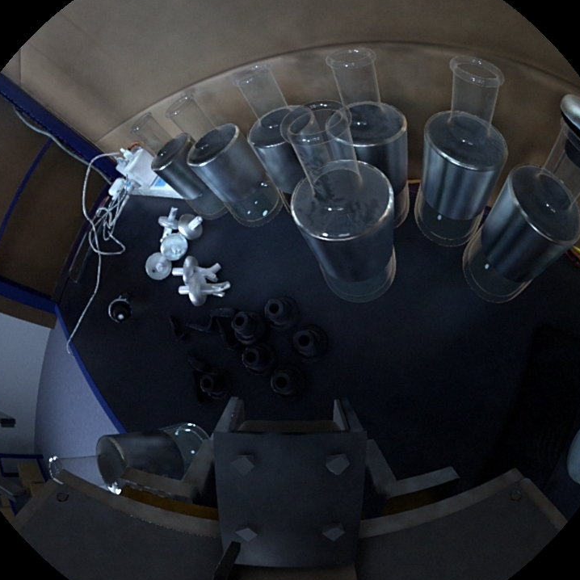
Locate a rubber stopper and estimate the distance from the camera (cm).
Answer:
(220, 381), 21.7 cm

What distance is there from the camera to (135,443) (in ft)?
0.463

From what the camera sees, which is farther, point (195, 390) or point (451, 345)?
point (195, 390)

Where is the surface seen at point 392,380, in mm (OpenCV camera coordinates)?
(81, 71, 177)

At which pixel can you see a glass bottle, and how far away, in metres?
(321, 206), 0.118 metres

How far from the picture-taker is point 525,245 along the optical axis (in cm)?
9.2

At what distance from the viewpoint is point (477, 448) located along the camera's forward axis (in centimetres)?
13.1

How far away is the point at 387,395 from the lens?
0.572ft

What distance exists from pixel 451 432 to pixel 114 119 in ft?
2.062

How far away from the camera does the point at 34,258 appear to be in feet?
1.348

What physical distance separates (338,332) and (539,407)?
0.636ft

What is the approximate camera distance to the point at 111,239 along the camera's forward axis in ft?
1.336

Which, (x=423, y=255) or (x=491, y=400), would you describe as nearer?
(x=491, y=400)

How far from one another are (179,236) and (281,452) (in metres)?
0.298

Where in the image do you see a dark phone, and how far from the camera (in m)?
(80, 263), 0.425 m

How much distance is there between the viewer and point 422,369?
0.560ft

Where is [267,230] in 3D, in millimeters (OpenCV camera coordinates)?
(-24, -64, 264)

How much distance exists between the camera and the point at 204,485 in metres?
0.062

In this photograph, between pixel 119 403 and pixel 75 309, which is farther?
pixel 75 309

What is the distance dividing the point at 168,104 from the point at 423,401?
428 millimetres
